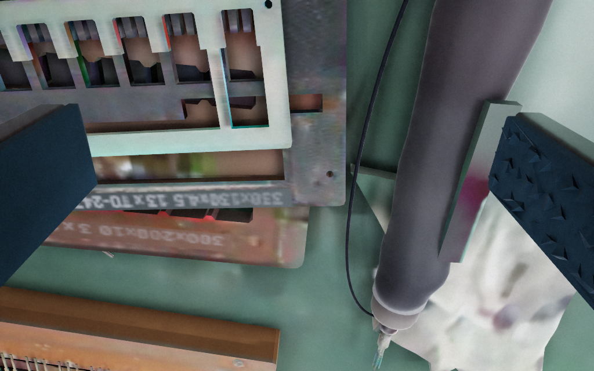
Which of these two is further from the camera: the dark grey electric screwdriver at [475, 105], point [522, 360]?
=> Point [522, 360].
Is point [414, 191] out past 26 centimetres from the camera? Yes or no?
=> No.
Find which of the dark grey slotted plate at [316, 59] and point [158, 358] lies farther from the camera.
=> Point [158, 358].
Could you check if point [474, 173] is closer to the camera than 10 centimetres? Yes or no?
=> No.
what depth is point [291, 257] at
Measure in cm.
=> 22.5 centimetres.
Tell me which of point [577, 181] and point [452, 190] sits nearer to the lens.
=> Point [577, 181].
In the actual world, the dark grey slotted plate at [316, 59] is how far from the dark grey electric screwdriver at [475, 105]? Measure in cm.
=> 6.5 centimetres.
